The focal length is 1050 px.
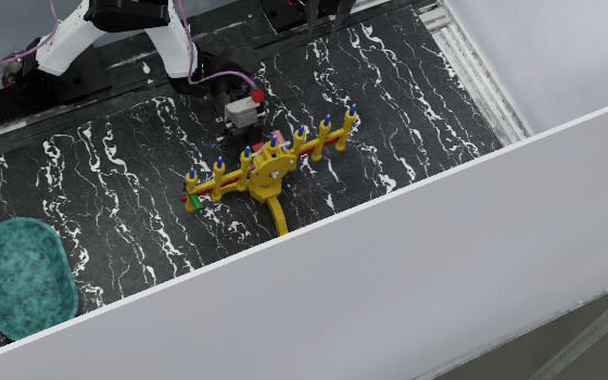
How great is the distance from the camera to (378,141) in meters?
2.121

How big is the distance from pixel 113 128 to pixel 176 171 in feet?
0.504

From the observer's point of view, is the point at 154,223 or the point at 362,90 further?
the point at 362,90

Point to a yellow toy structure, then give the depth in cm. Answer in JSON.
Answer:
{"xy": [300, 134], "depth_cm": 185.1}

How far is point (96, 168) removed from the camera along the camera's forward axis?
201.0 cm

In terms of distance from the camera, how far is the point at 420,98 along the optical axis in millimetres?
2181

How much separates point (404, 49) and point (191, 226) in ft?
2.011

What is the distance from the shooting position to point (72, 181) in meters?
1.991

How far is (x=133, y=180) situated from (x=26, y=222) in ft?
0.723

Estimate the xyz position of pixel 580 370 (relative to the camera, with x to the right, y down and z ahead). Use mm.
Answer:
(720, 471, 2781)

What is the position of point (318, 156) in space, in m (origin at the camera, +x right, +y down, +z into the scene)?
(0.027, -0.062, 1.976)

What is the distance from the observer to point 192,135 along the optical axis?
6.794ft

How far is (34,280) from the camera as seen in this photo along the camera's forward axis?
6.202 feet

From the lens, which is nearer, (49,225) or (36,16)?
(49,225)

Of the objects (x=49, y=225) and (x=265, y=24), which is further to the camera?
(x=265, y=24)

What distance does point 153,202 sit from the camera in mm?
1995

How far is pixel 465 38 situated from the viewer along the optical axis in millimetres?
2332

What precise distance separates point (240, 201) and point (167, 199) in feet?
0.457

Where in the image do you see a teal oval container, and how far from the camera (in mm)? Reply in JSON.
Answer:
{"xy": [22, 269], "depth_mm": 1896}
